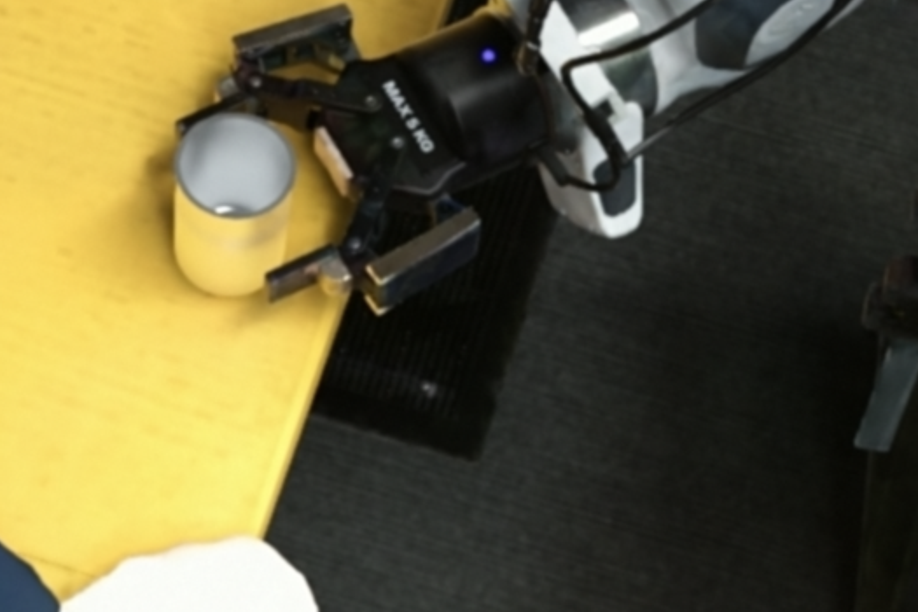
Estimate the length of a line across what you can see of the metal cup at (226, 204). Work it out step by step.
Actual span: about 5.5 cm
Edge pixels: (175, 204), (290, 204)
Span in the image = 290 - 175 = 115 px
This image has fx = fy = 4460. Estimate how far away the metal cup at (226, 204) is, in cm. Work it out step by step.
Depth = focal length * actual span / span in the image = 4460 * 5.5 / 115 = 213.3 cm
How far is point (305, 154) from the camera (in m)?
2.198
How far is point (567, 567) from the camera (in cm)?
292.9
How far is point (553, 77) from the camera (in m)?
2.134
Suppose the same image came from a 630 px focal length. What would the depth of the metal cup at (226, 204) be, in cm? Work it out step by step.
Depth = focal length * actual span / span in the image = 630 * 5.5 / 115 = 30.1 cm
